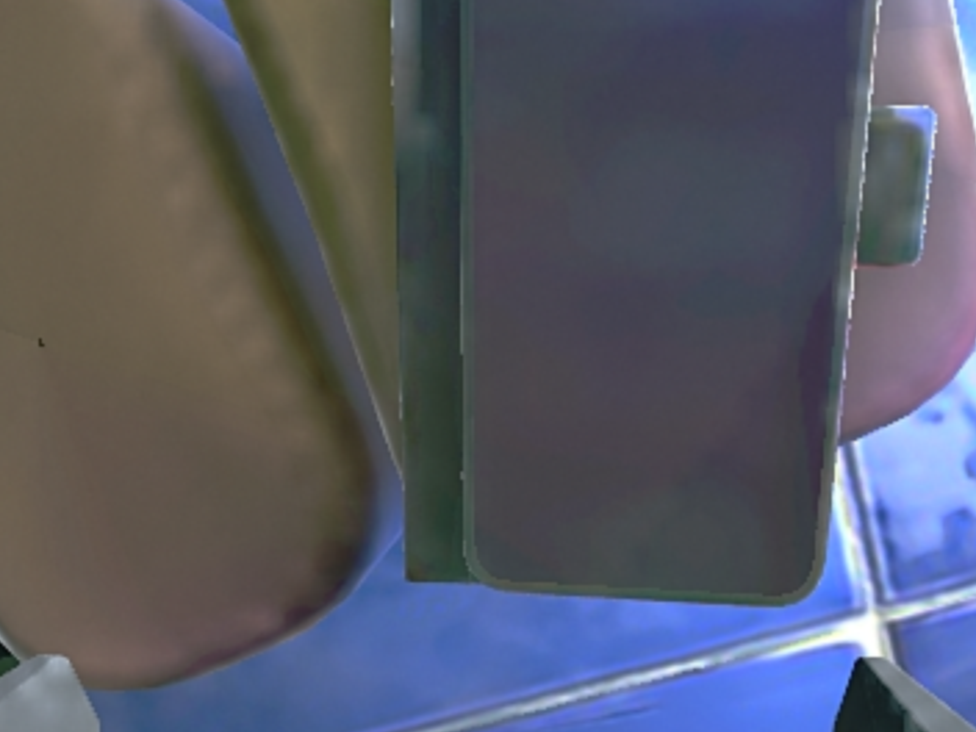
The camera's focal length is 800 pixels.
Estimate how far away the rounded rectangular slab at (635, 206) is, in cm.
15.3
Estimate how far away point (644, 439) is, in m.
0.155
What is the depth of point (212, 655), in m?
0.203
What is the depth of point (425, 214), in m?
0.161
